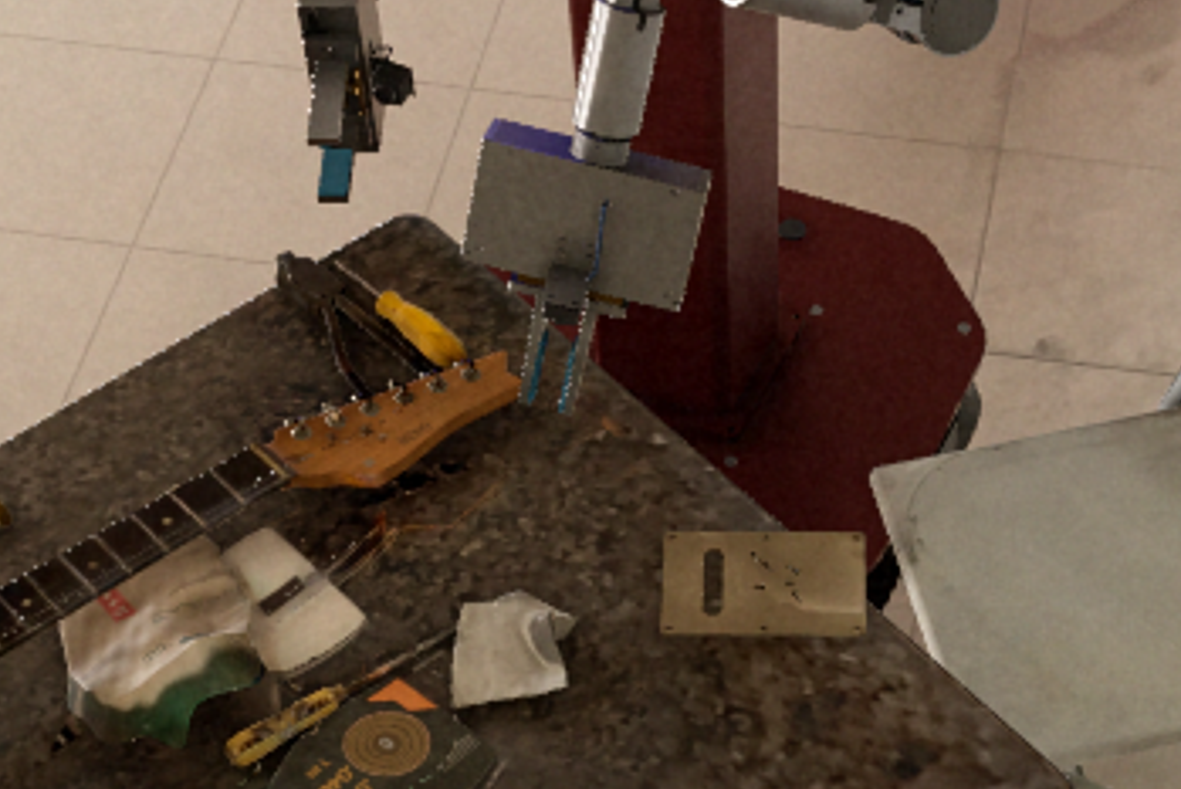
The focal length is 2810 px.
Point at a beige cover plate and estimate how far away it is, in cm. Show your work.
Pixel: (840, 584)
Endpoints: (664, 584), (866, 584)
Span in pixels = 866 - 664 = 202 px
True span ~ 13.9 cm
Depth = focal length * true span / span in pixels = 2810 * 13.9 / 202 = 193.4 cm
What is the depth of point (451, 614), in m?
1.919
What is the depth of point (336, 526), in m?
1.969
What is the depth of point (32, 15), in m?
3.474
